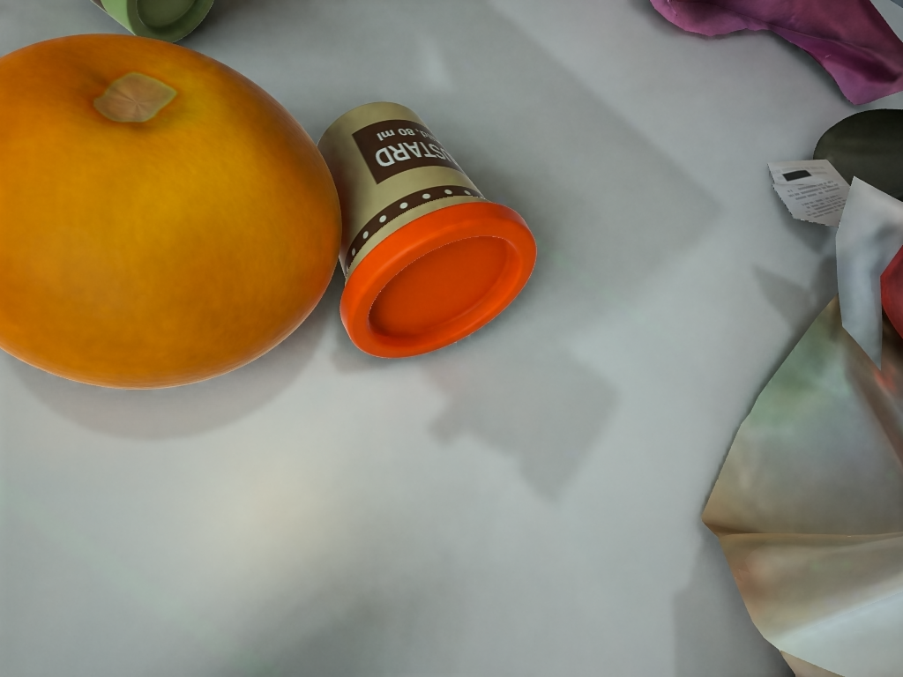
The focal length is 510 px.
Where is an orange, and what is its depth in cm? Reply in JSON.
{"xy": [102, 198], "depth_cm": 7.7}
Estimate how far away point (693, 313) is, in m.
0.192
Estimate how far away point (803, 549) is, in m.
0.124
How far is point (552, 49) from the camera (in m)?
0.237
